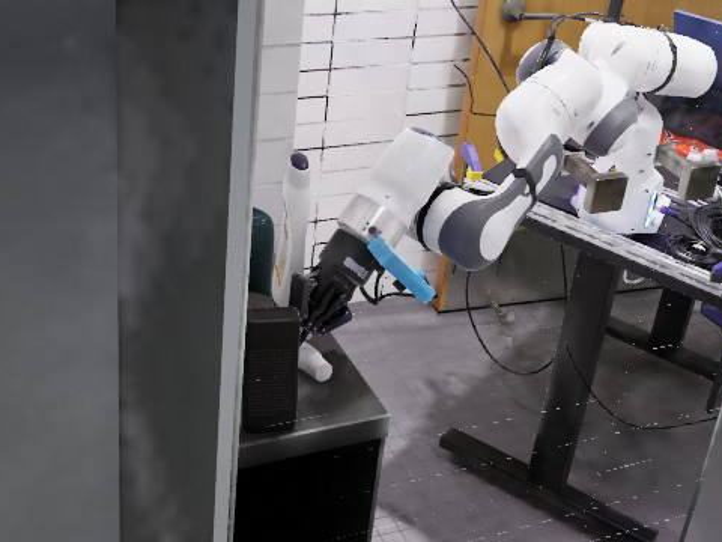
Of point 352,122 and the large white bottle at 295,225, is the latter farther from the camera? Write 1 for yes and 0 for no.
0
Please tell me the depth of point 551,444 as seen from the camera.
Around 2.72 metres.
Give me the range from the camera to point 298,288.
Its depth is about 1.59 metres.
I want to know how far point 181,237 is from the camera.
Its depth is about 1.45 metres.
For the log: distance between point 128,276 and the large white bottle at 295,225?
Looks like 0.27 metres.
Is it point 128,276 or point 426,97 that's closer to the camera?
Point 128,276 is closer.
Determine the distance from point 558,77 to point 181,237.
Around 0.67 metres.
